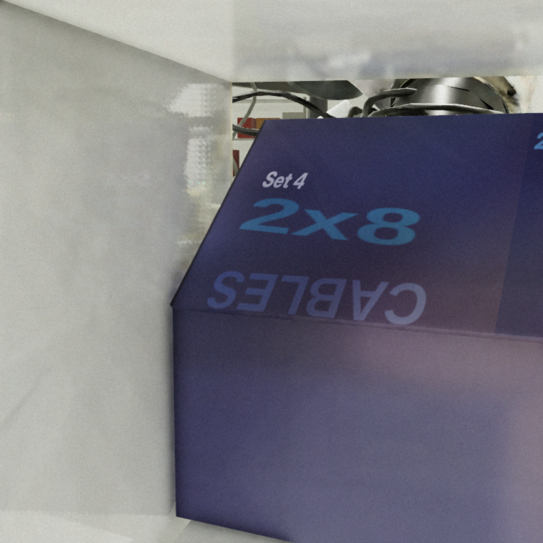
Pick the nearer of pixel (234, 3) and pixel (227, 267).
Pixel (234, 3)
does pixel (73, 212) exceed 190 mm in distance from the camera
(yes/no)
Yes
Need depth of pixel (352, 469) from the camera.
Roughly 330 mm
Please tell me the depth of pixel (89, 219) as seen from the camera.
Roughly 279 mm
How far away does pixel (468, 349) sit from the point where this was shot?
Roughly 302 mm
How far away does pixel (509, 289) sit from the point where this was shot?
Roughly 307 mm
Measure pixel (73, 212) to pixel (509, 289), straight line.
Roughly 171 mm
